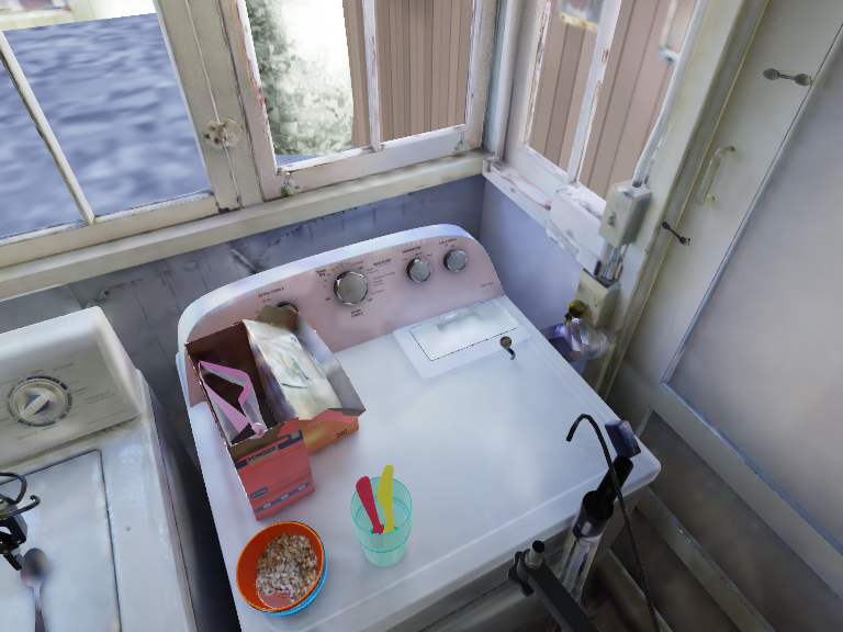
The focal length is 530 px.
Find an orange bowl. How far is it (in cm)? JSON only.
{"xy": [245, 583], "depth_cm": 74.8}
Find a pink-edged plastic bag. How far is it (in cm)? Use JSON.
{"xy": [238, 427], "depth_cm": 74.4}
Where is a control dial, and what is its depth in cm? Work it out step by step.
Pixel: (349, 291)
Edges: (333, 288), (367, 288)
Apparent span = 367 - 333 = 34 px
Actual span ≈ 7.0 cm
Depth = focal length * actual span / apparent span = 530 * 7.0 / 34 = 109.1 cm
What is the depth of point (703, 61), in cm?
78.1
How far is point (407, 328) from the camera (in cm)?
117.0
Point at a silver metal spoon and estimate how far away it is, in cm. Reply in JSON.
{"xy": [40, 561], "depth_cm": 79.9}
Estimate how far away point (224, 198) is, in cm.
115.4
